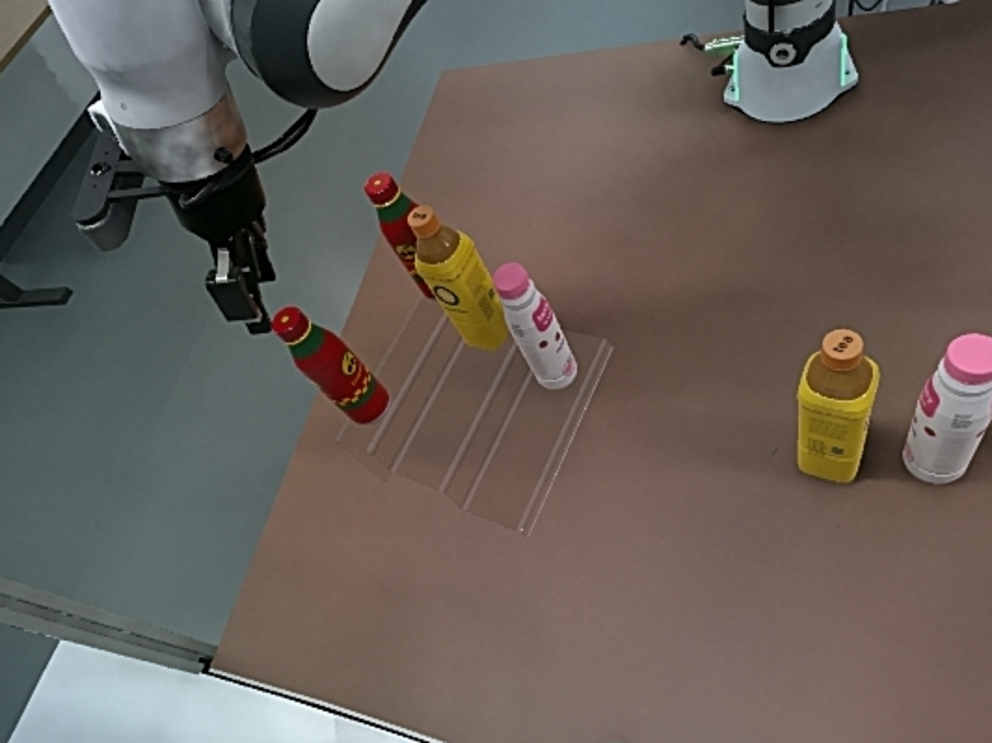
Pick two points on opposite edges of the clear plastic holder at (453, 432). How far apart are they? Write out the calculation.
Actual span ≈ 26.8 cm
Edge pixels: (381, 359), (571, 444)
Span in the image = √((571 − 381)² + (444 − 359)²) = 208 px
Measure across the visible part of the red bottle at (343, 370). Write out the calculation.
Actual span ≈ 5.5 cm
Edge pixels: (322, 392), (357, 357)
Span in the image = √((357 − 322)² + (392 − 357)²) = 49 px
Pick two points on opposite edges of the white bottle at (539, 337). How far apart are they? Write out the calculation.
Actual span ≈ 5.4 cm
Edge pixels: (519, 347), (559, 328)
Span in the image = √((559 − 519)² + (347 − 328)²) = 44 px
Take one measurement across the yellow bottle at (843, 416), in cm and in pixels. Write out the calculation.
Actual span ≈ 6.6 cm
Edge pixels: (798, 406), (869, 423)
Span in the image = √((869 − 798)² + (423 − 406)²) = 73 px
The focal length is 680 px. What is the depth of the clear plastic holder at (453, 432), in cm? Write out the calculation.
Depth = focal length × actual span ÷ span in the image = 680 × 26.8 ÷ 208 = 87.6 cm
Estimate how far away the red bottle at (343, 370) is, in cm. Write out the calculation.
Depth = focal length × actual span ÷ span in the image = 680 × 5.5 ÷ 49 = 76.3 cm
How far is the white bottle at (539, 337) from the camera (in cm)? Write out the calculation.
Depth = focal length × actual span ÷ span in the image = 680 × 5.4 ÷ 44 = 83.5 cm
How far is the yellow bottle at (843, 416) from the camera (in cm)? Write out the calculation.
Depth = focal length × actual span ÷ span in the image = 680 × 6.6 ÷ 73 = 61.5 cm
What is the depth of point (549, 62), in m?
1.34
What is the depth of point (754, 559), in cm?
73.0
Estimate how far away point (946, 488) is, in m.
0.70
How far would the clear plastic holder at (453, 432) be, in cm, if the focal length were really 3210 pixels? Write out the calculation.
Depth = focal length × actual span ÷ span in the image = 3210 × 26.8 ÷ 208 = 413.6 cm
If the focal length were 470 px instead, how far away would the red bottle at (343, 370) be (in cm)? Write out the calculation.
Depth = focal length × actual span ÷ span in the image = 470 × 5.5 ÷ 49 = 52.8 cm
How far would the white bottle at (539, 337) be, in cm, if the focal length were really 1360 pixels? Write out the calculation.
Depth = focal length × actual span ÷ span in the image = 1360 × 5.4 ÷ 44 = 166.9 cm
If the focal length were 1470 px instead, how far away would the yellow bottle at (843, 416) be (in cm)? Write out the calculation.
Depth = focal length × actual span ÷ span in the image = 1470 × 6.6 ÷ 73 = 132.9 cm
